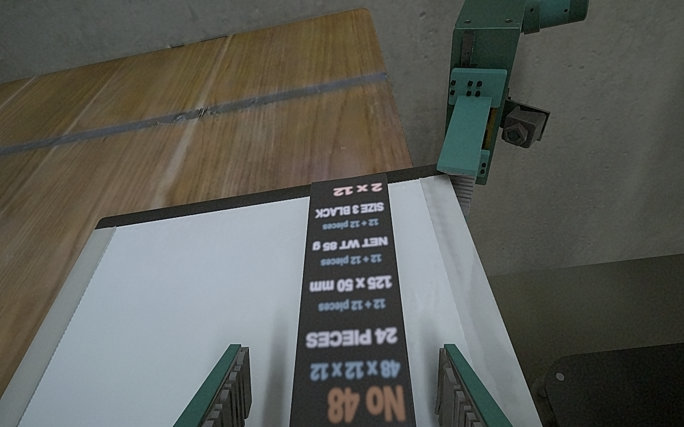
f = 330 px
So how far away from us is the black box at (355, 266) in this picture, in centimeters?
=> 15.8
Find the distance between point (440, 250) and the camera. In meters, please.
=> 0.200
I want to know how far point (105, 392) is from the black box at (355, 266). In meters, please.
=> 0.154
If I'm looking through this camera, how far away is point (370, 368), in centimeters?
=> 12.8
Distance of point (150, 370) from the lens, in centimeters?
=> 18.4
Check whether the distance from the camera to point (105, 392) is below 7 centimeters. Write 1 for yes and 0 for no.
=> 0
